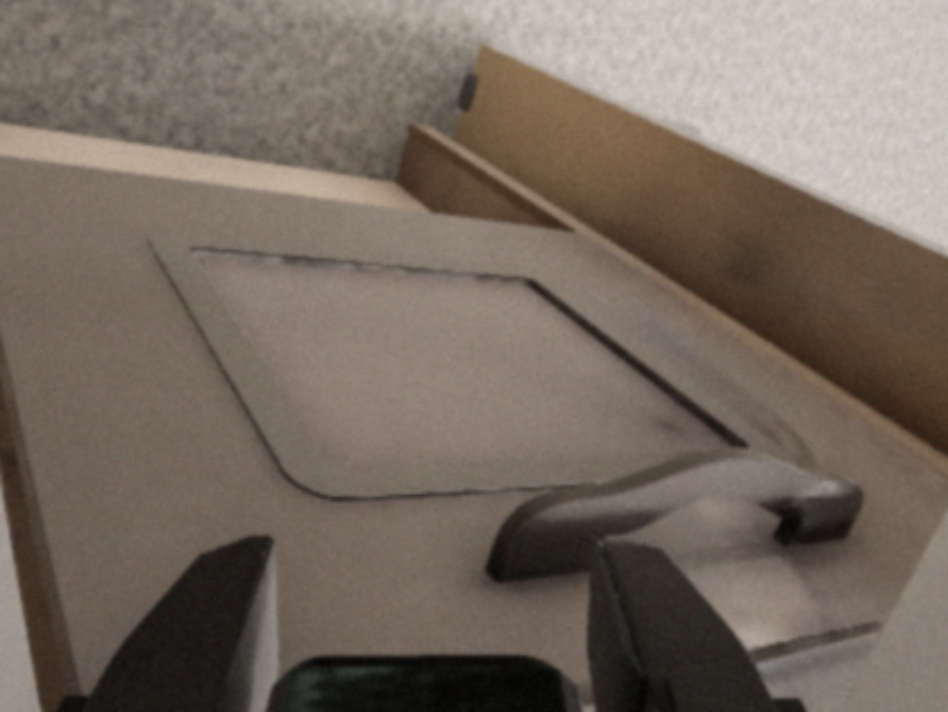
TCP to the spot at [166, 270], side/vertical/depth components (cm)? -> 9.9 left / 0.4 up / 18.9 forward
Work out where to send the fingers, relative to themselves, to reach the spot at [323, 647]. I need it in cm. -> 2.3 left / 2.9 down / 2.4 forward
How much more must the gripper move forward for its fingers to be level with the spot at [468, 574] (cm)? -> 6.0
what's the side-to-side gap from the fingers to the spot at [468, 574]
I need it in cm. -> 0.7 right
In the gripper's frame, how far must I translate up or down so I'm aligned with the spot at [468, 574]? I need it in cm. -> 3.6 down
